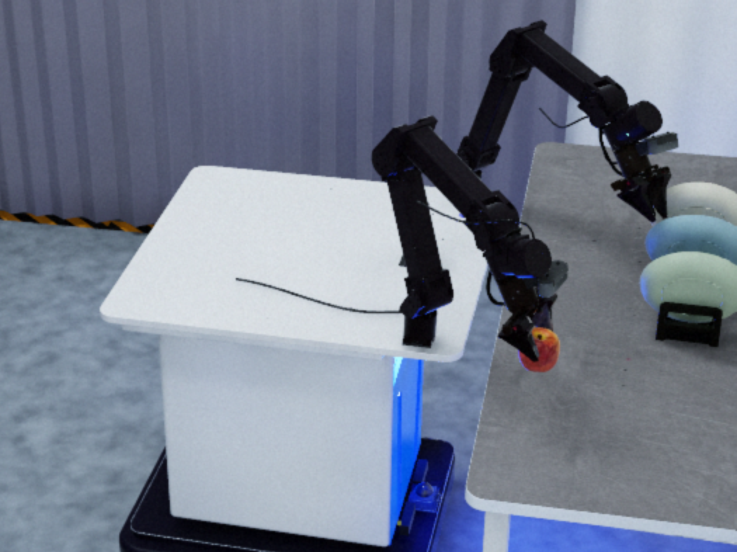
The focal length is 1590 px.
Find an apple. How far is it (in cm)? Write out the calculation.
Position in the image: (549, 342)
Opposite edges: (527, 370), (553, 332)
Apparent span = √((553 − 527)² + (370 − 332)²) = 46 px
Actual span ≈ 7.9 cm
Distance from the camera = focal length × actual span / apparent span = 1590 × 7.9 / 46 = 273.1 cm
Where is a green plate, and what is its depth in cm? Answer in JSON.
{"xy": [674, 273], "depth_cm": 290.9}
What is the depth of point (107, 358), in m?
4.388
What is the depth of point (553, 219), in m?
3.421
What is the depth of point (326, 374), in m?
3.229
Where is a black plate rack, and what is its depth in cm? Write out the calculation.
Position in the image: (675, 326)
Opposite edges: (657, 320), (720, 327)
Apparent span = √((720 − 657)² + (327 − 320)²) = 63 px
Actual span ≈ 11.4 cm
Distance from the camera = focal length × actual span / apparent span = 1590 × 11.4 / 63 = 287.7 cm
